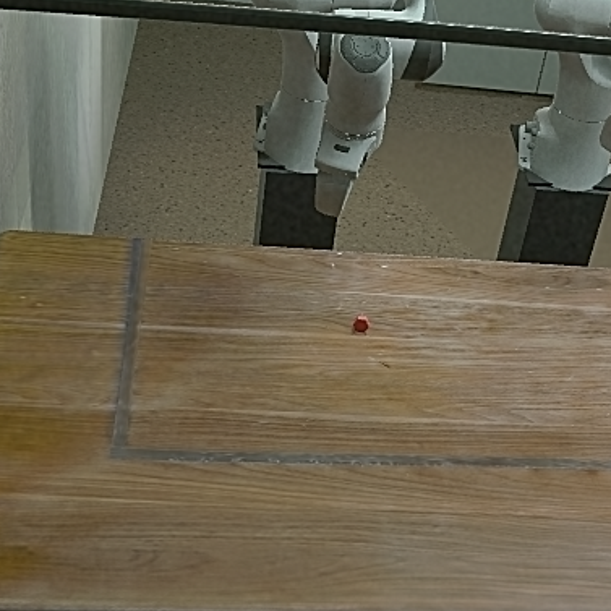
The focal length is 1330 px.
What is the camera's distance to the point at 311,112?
91.45 inches

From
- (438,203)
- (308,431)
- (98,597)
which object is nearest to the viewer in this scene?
(98,597)

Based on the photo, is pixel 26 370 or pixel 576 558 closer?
pixel 576 558

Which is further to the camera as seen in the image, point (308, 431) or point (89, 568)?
point (308, 431)

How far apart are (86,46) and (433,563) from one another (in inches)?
72.63

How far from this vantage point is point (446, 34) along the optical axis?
107.4cm

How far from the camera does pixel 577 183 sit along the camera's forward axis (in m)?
2.429

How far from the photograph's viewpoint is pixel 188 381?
1938 mm

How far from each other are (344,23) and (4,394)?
0.992 metres

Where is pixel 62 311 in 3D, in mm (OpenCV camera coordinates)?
(-365, 9, 2028)

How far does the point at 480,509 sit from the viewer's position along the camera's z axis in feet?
5.911

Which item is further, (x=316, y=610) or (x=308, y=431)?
(x=308, y=431)

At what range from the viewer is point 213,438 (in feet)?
6.087

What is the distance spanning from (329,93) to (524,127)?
33.41 inches

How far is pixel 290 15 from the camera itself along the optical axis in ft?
3.501

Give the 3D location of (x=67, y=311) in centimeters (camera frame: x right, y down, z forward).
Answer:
(-35.8, 0.9, 202.9)

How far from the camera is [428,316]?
2108 millimetres

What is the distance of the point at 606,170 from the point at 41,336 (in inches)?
43.87

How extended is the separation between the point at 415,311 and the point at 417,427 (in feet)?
0.855

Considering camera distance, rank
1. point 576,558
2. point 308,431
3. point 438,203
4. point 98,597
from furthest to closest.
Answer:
point 438,203 > point 308,431 > point 576,558 > point 98,597

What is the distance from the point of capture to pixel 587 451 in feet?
6.263

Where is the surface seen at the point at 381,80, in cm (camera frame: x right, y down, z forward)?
(10.3, -30.5, 178.6)

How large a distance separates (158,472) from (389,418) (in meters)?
0.346
